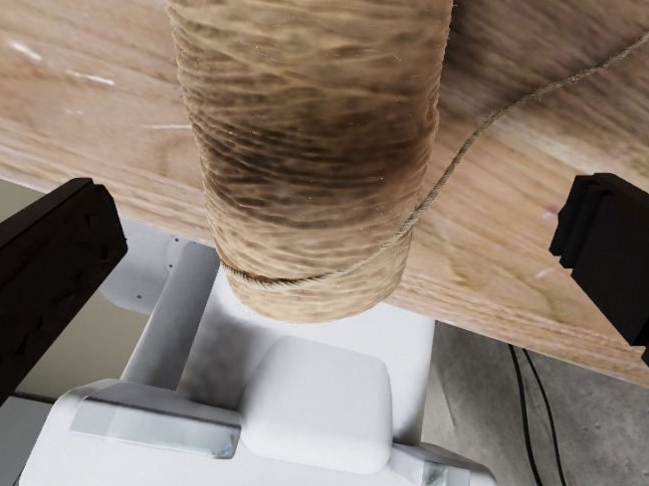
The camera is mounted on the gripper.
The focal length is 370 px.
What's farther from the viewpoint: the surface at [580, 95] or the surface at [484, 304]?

surface at [484, 304]

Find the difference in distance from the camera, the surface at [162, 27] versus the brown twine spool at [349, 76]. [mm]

54

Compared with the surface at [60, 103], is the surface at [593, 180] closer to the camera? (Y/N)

Y.

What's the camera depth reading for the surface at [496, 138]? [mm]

147

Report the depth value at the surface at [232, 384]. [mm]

420

